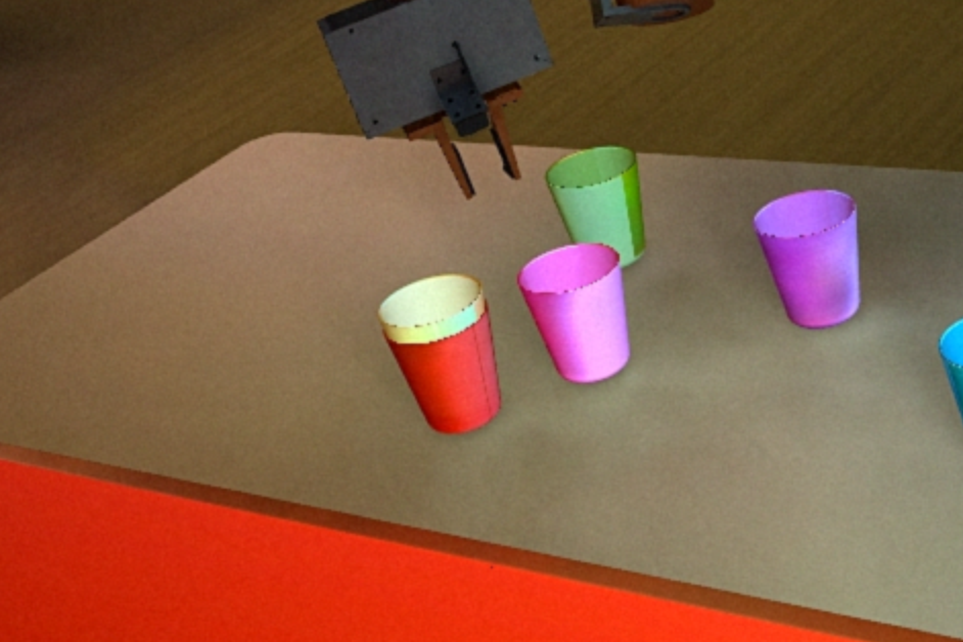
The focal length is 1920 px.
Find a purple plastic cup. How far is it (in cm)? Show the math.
Position in the image: (794, 248)
Edges: (803, 190), (809, 328)
Size in pixels = sqrt((809 - 803)^2 + (328 - 190)^2) = 138 px
Physical size: about 10.4 cm
Distance from the camera = focal length * physical size / size in pixels = 1920 * 10.4 / 138 = 144.7 cm
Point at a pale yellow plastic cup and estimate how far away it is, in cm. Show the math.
Position in the image: (461, 303)
Edges: (382, 325), (482, 292)
Size in pixels = sqrt((482 - 382)^2 + (325 - 292)^2) = 105 px
Physical size: about 7.8 cm
Distance from the camera = focal length * physical size / size in pixels = 1920 * 7.8 / 105 = 142.6 cm
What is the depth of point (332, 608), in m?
0.597
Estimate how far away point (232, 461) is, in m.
1.408
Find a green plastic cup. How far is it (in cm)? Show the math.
Position in the image: (585, 211)
Edges: (558, 212), (641, 203)
Size in pixels = sqrt((641 - 558)^2 + (212 - 203)^2) = 83 px
Physical size: about 6.7 cm
Distance from the camera = focal length * physical size / size in pixels = 1920 * 6.7 / 83 = 155.0 cm
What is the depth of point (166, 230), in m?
1.832
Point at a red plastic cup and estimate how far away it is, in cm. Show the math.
Position in the image: (456, 381)
Edges: (409, 385), (494, 360)
Size in pixels = sqrt((494 - 409)^2 + (385 - 360)^2) = 89 px
Physical size: about 6.3 cm
Distance from the camera = focal length * physical size / size in pixels = 1920 * 6.3 / 89 = 135.9 cm
